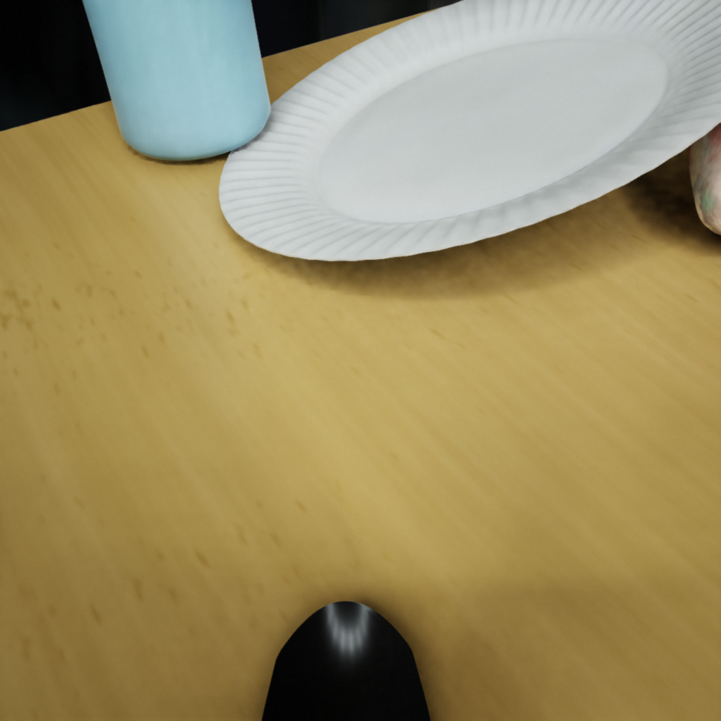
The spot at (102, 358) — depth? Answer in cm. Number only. 27.2
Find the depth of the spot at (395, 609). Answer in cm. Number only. 20.2
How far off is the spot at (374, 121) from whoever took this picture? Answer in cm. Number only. 37.0
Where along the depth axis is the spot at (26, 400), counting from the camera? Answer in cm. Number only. 25.8
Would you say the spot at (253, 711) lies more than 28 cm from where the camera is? no
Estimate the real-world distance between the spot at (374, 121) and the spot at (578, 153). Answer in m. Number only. 0.118
